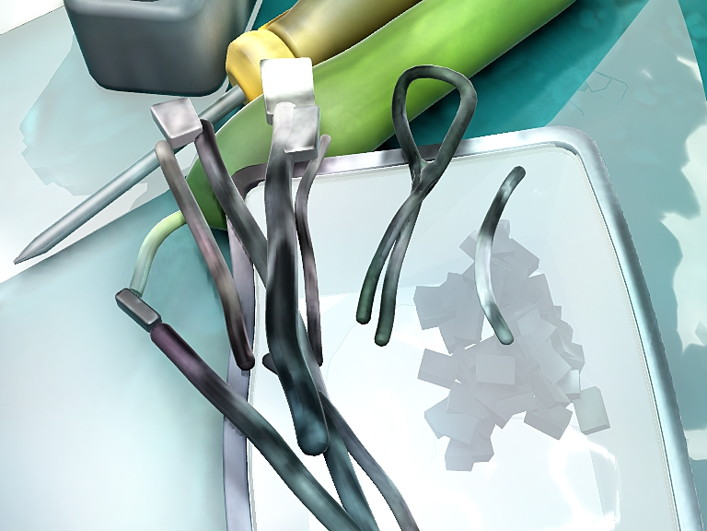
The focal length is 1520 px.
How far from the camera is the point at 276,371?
1.071 ft

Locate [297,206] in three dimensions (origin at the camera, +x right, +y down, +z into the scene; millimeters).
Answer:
(-13, -14, 353)

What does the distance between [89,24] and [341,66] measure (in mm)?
72

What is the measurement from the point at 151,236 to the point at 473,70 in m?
0.10

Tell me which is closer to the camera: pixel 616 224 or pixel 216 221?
pixel 616 224

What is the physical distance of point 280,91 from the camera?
0.37 meters

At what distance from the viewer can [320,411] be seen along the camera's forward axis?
317 millimetres

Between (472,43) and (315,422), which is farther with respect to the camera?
(472,43)

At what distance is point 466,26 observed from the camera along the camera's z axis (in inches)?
16.34

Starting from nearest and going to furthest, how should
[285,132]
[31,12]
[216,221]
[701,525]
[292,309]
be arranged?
1. [701,525]
2. [292,309]
3. [285,132]
4. [216,221]
5. [31,12]

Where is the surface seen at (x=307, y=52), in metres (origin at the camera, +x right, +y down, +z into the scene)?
(-0.013, -0.059, 0.418)

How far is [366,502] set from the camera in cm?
30.9

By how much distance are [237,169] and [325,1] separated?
5.9 cm

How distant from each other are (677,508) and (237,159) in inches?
5.79

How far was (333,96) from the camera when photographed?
0.40m

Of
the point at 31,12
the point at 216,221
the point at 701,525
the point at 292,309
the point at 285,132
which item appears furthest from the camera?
the point at 31,12

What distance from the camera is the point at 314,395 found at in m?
0.32

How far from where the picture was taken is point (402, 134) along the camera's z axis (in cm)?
36.2

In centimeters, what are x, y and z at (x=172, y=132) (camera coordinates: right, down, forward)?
(-4.3, -3.2, 36.3)

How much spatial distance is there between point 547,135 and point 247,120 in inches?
3.17

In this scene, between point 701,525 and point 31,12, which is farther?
point 31,12

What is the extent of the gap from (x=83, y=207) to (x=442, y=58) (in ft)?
0.34

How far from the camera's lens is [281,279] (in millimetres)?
334
